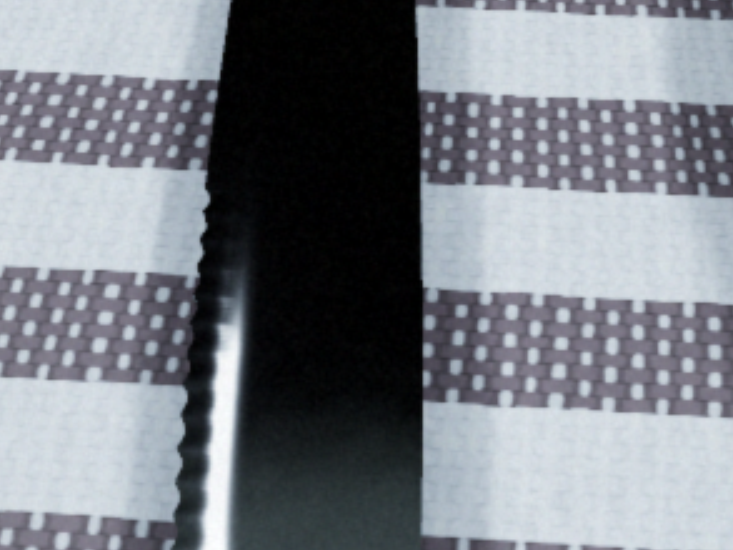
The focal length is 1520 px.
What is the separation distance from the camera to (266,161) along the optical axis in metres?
0.11

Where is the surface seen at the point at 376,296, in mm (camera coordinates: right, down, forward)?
(1, 1, 101)

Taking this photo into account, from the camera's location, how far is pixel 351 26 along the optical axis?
11.7 cm

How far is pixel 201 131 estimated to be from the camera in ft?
0.44

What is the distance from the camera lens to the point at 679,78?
13.8 cm

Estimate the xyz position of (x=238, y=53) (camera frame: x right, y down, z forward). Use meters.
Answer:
(-0.010, -0.017, 0.116)

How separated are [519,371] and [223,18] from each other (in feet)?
0.16

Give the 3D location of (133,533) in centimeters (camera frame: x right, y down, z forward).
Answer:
(-1.6, 1.8, 10.7)

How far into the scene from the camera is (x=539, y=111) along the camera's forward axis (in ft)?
0.44

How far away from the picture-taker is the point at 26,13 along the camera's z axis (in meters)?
0.14

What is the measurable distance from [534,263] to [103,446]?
0.04m

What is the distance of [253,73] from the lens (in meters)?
0.11

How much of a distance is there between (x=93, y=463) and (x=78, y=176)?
29mm

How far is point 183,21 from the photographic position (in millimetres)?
142

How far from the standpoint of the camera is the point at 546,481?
0.361ft
